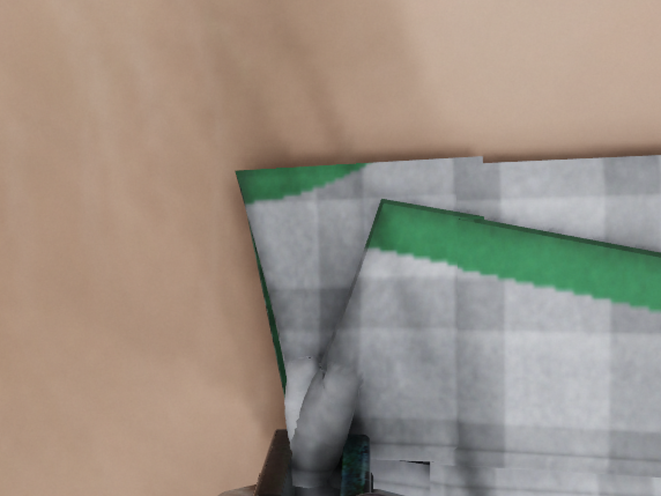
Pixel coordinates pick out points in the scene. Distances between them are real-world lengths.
Calculate the distance from point (651, 272) to point (312, 245). A rough figure will do.
9 cm.
How far is point (651, 272) from me, looking through this camera? A rough figure will do.
13 cm.
how far point (355, 411) from point (567, 478)
A rough figure will do.
6 cm.
